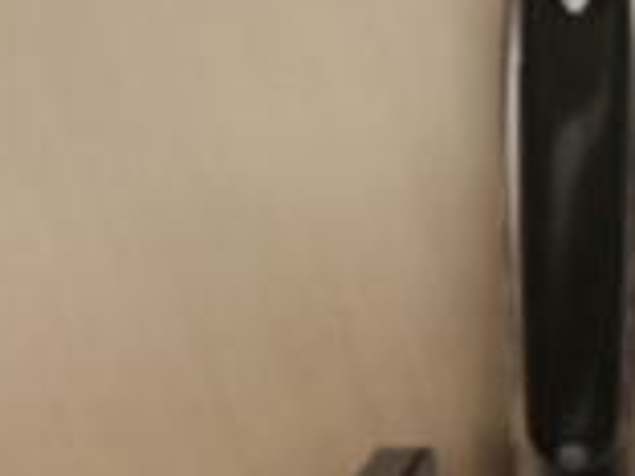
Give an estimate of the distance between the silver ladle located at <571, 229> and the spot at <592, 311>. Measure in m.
About 0.011 m apart.
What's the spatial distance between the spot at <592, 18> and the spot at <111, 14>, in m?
Looks like 0.069 m.
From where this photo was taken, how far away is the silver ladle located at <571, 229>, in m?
The depth is 0.160 m.
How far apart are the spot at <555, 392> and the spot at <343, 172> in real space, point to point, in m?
0.045 m
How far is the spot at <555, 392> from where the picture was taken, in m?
The depth is 0.164 m.
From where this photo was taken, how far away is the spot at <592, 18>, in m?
The camera is 0.162 m from the spot at <592, 18>.
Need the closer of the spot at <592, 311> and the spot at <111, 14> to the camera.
The nearer one is the spot at <592, 311>.
